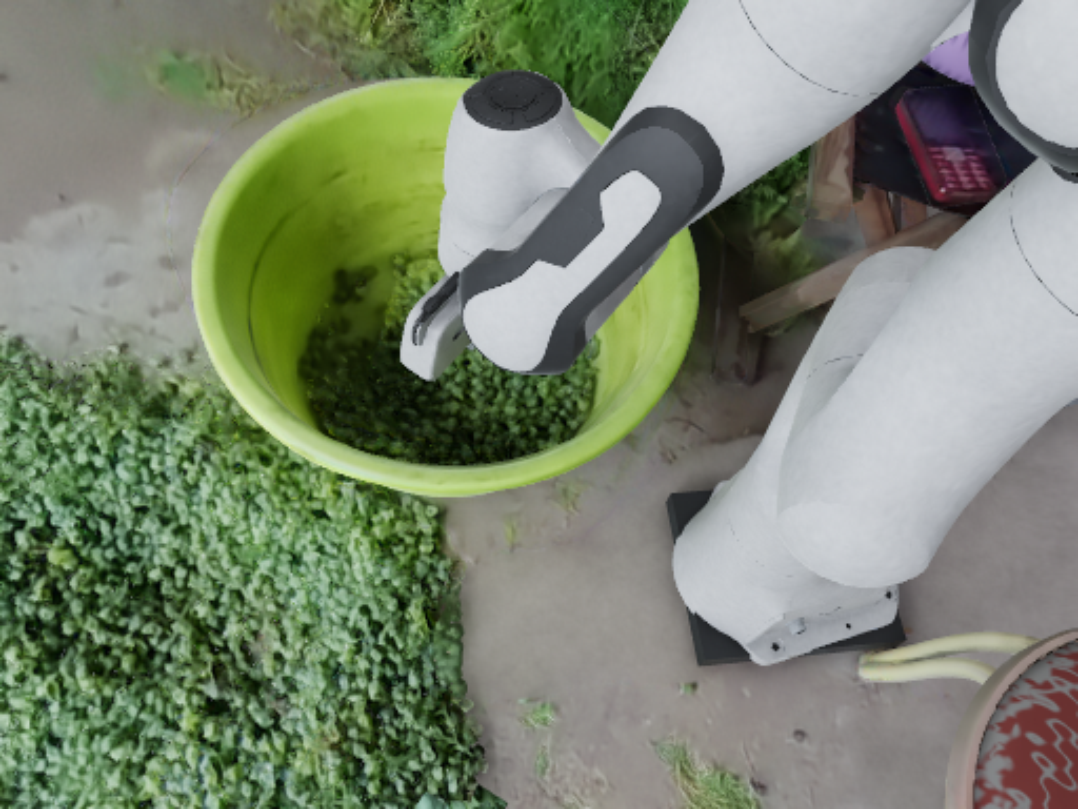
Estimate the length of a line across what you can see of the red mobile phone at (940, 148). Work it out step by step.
Actual size ~ 6.6 cm
Endpoints: (913, 158), (987, 131)
Size in pixels = sqrt((987 - 913)**2 + (158 - 131)**2) = 79 px
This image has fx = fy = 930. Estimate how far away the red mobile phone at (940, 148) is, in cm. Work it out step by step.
Distance = focal length * actual size / size in pixels = 930 * 6.6 / 79 = 77.7 cm
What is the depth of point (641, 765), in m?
0.842
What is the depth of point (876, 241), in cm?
90.6
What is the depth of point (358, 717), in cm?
79.5
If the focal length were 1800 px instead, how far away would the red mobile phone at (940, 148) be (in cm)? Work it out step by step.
Distance = focal length * actual size / size in pixels = 1800 * 6.6 / 79 = 150.4 cm
